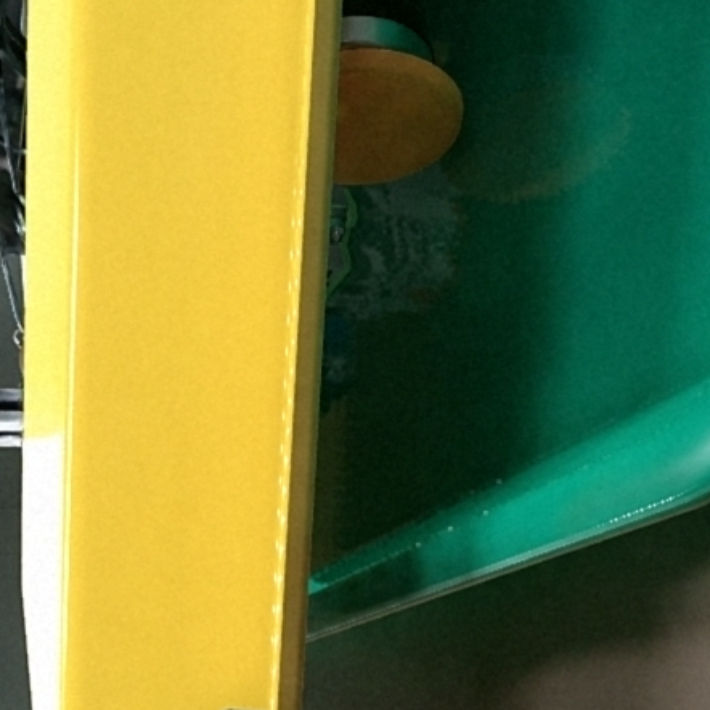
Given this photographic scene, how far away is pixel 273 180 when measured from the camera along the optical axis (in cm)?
14.8

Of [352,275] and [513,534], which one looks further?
[352,275]

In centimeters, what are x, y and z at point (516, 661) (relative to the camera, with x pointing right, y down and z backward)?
(2.9, 5.5, -18.0)

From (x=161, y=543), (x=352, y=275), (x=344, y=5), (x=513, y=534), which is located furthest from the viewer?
(x=352, y=275)

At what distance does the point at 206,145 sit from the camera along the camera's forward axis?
148 mm

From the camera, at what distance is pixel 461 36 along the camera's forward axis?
8.01 inches

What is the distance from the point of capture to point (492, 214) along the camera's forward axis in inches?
7.46

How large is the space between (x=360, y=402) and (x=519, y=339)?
0.071m

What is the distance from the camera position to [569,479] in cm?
12.0

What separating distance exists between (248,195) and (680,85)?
6.1 centimetres

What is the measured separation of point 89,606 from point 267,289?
0.054 meters

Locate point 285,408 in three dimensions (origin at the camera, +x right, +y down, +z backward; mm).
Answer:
(-10, 8, -149)

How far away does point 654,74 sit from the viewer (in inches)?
5.86

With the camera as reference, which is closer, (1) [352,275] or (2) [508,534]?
(2) [508,534]

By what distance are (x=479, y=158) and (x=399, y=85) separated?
0.85 inches

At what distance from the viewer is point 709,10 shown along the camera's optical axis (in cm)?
13.9

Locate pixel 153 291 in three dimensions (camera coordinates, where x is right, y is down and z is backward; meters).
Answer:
(-0.029, -0.009, -0.149)

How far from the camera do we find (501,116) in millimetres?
188

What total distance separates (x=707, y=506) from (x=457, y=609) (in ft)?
0.248

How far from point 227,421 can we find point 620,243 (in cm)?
6.4

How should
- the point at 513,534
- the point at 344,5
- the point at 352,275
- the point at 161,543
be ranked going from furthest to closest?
the point at 352,275 → the point at 344,5 → the point at 161,543 → the point at 513,534

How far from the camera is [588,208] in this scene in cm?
16.2
